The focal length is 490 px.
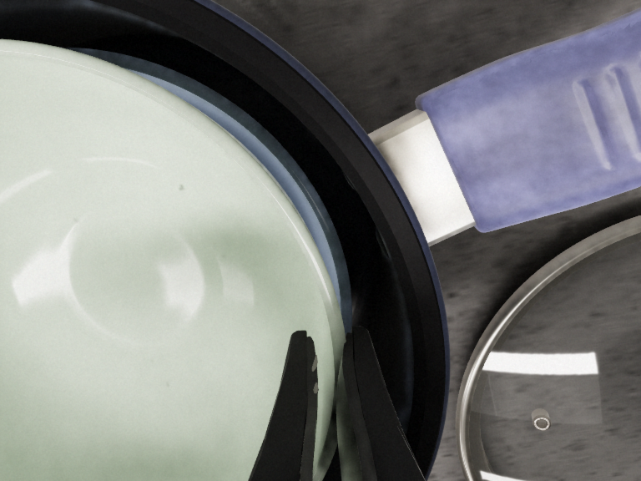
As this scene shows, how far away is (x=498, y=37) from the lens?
16.0 cm

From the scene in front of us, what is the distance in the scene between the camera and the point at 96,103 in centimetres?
12.2

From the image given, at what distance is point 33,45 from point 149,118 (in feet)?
0.13

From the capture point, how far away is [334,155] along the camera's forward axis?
3.54 inches

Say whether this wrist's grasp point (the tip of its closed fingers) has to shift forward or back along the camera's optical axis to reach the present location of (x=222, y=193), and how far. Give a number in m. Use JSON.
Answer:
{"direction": "forward", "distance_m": 0.028}

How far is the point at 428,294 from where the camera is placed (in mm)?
95

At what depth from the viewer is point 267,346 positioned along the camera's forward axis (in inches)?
5.93

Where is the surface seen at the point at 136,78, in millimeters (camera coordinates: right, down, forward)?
(-33, -29, 87)

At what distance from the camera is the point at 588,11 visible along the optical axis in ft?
0.51

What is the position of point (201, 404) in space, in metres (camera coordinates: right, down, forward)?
(-0.038, 0.053, 0.159)

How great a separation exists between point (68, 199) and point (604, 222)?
18.0 centimetres

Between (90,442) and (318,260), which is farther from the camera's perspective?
(90,442)

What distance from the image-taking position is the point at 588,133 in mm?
86

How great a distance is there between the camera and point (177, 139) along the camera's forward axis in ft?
0.43

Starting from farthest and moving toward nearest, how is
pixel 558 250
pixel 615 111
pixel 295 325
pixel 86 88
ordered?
pixel 558 250 > pixel 295 325 > pixel 86 88 > pixel 615 111

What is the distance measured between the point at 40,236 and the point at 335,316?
10.6 centimetres

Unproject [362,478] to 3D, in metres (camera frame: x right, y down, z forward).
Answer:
(0.006, 0.035, 0.073)

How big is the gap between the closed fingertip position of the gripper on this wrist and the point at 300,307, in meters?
0.03

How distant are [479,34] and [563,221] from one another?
7.2 centimetres

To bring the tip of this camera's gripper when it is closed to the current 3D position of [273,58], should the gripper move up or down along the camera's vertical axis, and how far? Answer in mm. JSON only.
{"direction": "up", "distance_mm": 54}

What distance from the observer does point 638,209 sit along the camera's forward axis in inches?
6.87

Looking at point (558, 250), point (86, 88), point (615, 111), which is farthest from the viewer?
point (558, 250)

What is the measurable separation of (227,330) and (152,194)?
0.05m

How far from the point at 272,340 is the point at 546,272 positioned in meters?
0.10

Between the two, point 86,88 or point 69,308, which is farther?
point 69,308

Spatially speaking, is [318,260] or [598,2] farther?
[598,2]

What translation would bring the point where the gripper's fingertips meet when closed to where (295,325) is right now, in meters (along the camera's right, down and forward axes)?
(-0.010, 0.001, 0.029)
